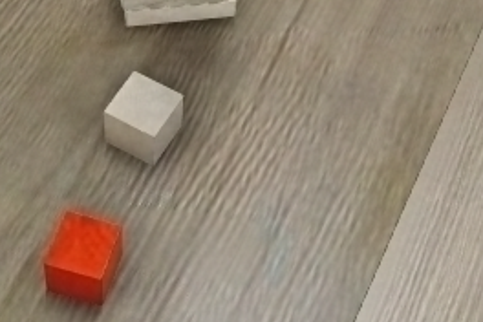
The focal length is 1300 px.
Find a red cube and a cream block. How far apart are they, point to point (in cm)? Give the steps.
Red cube: at (85, 249), depth ≈ 61.2 cm
Cream block: at (156, 114), depth ≈ 66.2 cm
Gap across the image ≈ 6.5 cm
Depth gap = 66.2 - 61.2 = 5.0 cm
Total distance = sqrt(gap across the image^2 + depth gap^2) = sqrt(6.5^2 + 5.0^2) = 8.2 cm
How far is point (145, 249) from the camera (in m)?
0.650
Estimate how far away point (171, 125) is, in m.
0.674
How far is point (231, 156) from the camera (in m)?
0.688
